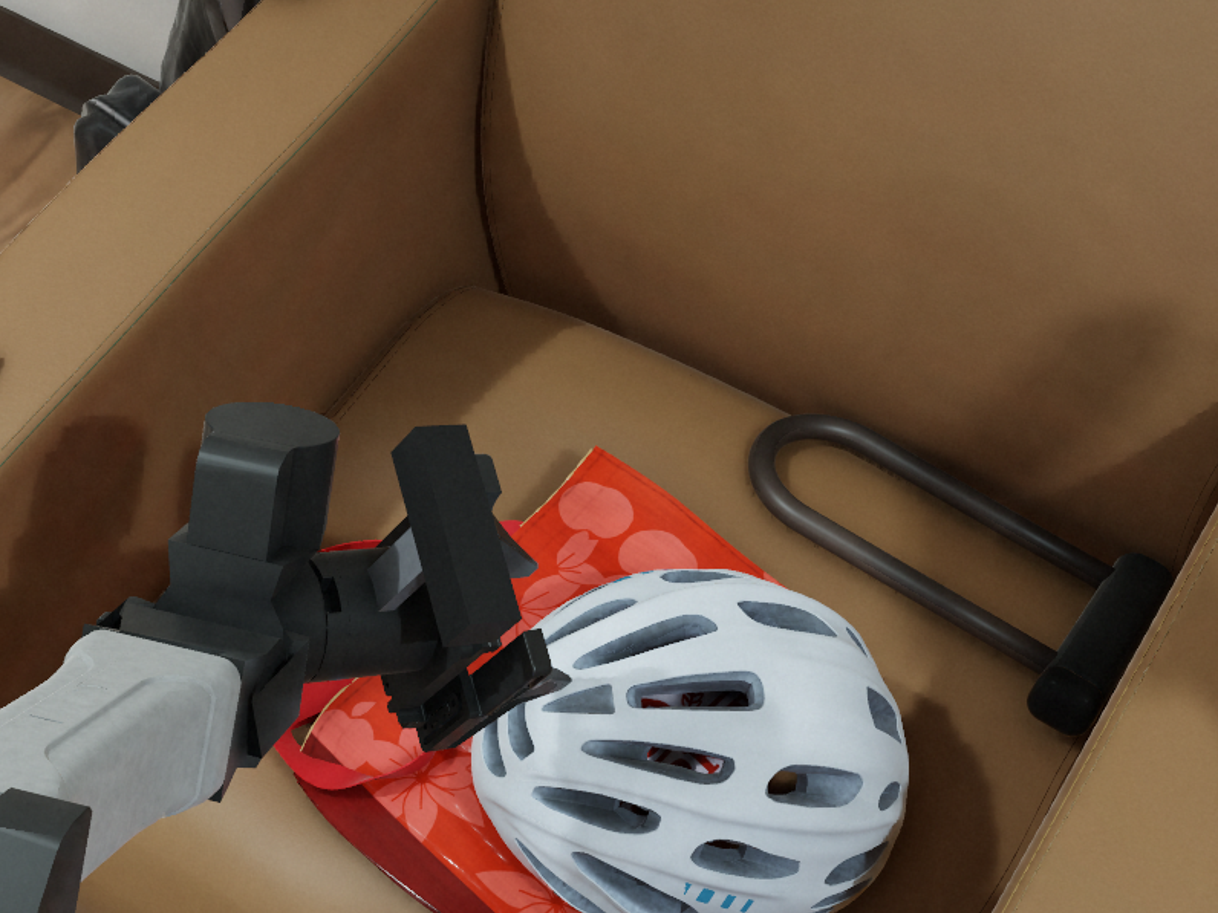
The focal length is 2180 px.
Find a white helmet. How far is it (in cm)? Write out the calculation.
Location: (652, 895)
Opposite edges: (532, 873), (892, 697)
Size in pixels = √((892 - 532)² + (873 - 697)²) = 401 px
True size ≈ 22.4 cm
Depth = focal length · true size / size in pixels = 2180 · 22.4 / 401 = 121.8 cm
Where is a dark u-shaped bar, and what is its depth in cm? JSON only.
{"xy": [1126, 583], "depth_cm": 139.2}
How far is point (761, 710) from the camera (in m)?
1.163
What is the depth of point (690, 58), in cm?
135.4
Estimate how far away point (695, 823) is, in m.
1.142
